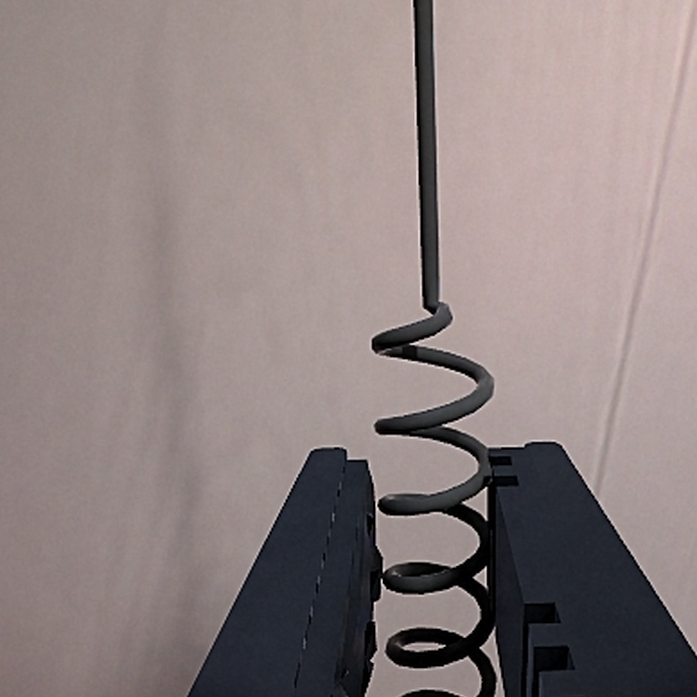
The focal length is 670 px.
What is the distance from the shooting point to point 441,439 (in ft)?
0.224

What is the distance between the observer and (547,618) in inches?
1.61

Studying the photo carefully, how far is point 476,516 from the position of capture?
6.7cm

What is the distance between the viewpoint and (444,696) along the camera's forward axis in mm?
73

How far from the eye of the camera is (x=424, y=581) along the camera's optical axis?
0.198ft

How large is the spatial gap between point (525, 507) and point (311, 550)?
1.7cm

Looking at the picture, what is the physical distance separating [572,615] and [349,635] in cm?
1.5

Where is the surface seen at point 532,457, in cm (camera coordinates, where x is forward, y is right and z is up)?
(6.1, 1.8, -1.1)

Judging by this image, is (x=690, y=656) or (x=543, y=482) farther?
(x=543, y=482)

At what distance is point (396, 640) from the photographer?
0.067m

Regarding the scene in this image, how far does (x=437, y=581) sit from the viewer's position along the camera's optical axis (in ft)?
0.197

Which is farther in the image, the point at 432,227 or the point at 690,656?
the point at 432,227

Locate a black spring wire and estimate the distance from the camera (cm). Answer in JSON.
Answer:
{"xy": [430, 250], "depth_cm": 6.1}

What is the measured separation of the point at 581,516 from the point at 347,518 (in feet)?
0.062

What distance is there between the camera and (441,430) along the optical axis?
6.8 cm

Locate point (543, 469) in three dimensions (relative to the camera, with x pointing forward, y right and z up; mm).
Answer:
(59, 18, -11)
